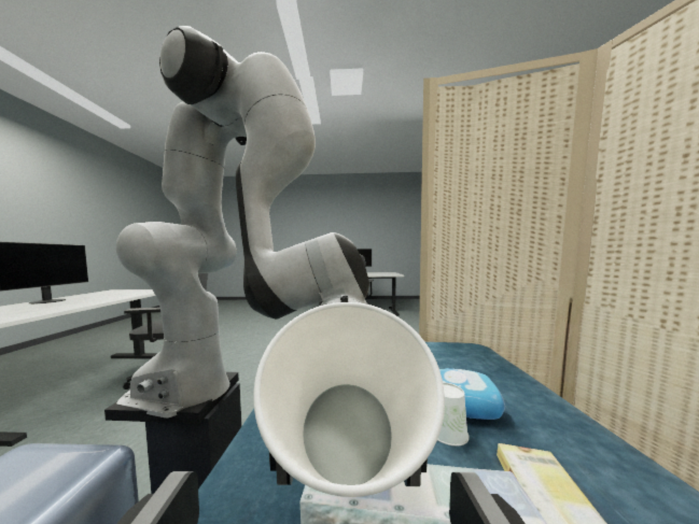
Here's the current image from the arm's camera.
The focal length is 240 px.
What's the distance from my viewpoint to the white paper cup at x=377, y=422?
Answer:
14.4 centimetres
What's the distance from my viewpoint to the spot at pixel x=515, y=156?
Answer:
90.1 centimetres
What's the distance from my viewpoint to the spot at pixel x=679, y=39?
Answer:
69.3 centimetres
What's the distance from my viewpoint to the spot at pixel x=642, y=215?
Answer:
73.4 centimetres
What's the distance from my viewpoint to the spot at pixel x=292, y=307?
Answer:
34.6 centimetres
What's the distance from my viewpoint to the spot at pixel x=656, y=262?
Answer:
70.7 centimetres
